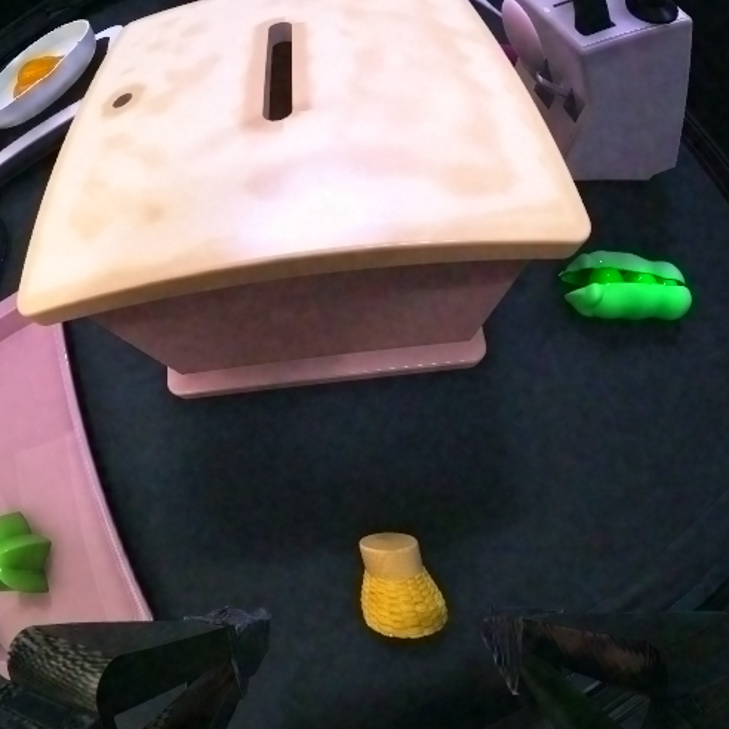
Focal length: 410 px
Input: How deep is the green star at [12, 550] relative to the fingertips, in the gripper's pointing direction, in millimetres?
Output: Close to 27 millimetres.
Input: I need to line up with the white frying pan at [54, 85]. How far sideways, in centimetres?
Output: 22.6 centimetres left.
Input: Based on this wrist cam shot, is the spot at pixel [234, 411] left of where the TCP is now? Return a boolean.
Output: True
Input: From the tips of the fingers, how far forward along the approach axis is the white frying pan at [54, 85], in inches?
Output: Close to 2.1 inches.
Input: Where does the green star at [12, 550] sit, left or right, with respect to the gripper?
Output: Left.
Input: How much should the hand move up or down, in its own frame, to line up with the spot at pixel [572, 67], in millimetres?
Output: Go 218 millimetres up.
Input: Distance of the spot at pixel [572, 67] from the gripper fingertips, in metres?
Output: 0.236 metres from the fingertips.
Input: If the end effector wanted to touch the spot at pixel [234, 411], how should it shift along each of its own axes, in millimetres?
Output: It's 64 millimetres left, 63 millimetres up and 70 millimetres forward.
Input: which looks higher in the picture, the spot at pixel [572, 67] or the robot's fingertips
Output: In the picture, the spot at pixel [572, 67] appears higher than the robot's fingertips.
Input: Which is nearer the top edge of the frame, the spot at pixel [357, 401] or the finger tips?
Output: The spot at pixel [357, 401] is nearer the top of the frame than the finger tips.
